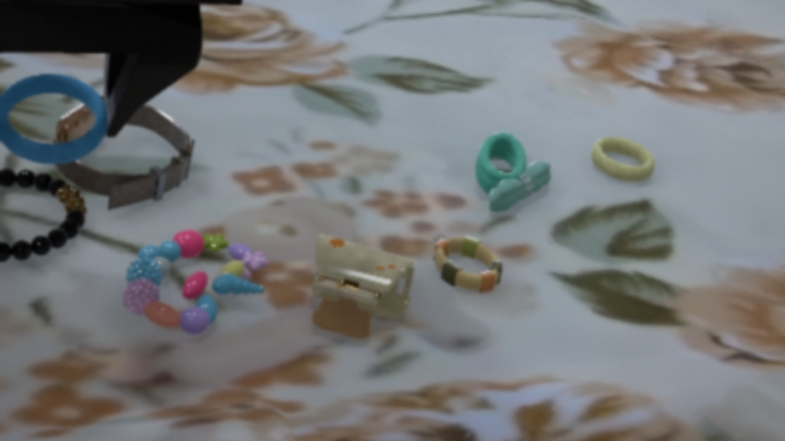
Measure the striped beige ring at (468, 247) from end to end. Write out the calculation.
Physical size ≈ 2.9 cm
Endpoints: (433, 255), (502, 270)
Apparent size = sqrt((502 - 433)^2 + (270 - 255)^2) = 71 px
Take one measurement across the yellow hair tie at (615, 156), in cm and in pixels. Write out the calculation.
Physical size ≈ 3.1 cm
Endpoints: (591, 151), (653, 166)
Apparent size = sqrt((653 - 591)^2 + (166 - 151)^2) = 64 px
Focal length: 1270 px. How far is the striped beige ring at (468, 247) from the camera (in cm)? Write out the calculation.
Depth = focal length * physical size / apparent size = 1270 * 2.9 / 71 = 51.9 cm
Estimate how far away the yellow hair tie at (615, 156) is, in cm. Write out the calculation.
Depth = focal length * physical size / apparent size = 1270 * 3.1 / 64 = 61.5 cm
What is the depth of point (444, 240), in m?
0.54
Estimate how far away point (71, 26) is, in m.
0.38
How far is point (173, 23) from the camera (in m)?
0.39
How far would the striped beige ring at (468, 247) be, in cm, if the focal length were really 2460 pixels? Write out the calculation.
Depth = focal length * physical size / apparent size = 2460 * 2.9 / 71 = 100.5 cm
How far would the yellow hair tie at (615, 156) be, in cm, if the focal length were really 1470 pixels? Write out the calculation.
Depth = focal length * physical size / apparent size = 1470 * 3.1 / 64 = 71.2 cm
